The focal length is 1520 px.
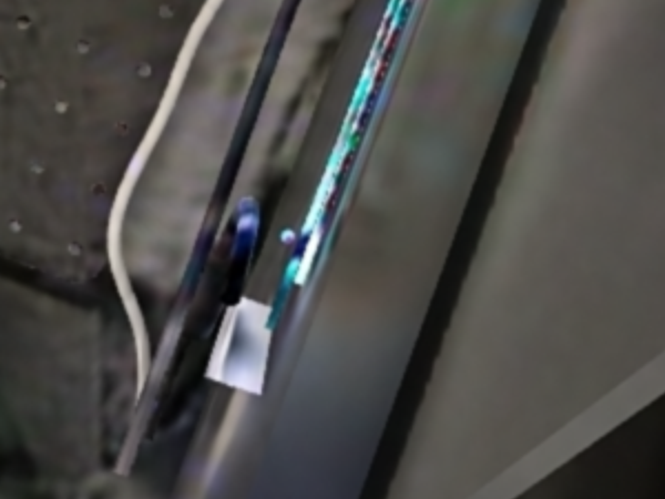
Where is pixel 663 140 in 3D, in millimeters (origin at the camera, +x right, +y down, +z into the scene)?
(71, -23, 334)

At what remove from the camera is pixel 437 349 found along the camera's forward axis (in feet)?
1.480

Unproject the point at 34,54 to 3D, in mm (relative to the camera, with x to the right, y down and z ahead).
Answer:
(-117, -77, 593)

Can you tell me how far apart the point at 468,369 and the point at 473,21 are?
0.344ft

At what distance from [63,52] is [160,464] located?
0.168 m

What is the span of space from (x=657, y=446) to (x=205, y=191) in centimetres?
21.4

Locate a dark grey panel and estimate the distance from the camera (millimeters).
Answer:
(493,185), 461 millimeters

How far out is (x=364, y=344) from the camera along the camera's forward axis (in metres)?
0.437

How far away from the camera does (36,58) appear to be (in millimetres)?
593

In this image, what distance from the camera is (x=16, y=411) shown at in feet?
1.946

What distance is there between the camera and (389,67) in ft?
1.562

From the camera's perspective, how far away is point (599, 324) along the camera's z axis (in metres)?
0.329

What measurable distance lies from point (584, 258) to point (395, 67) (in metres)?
0.128

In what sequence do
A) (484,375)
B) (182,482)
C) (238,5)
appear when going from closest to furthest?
(484,375), (182,482), (238,5)

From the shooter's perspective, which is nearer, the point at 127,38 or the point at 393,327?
the point at 393,327

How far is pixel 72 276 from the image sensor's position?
59.1 cm

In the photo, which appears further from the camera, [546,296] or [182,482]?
[182,482]

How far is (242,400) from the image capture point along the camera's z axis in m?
0.509
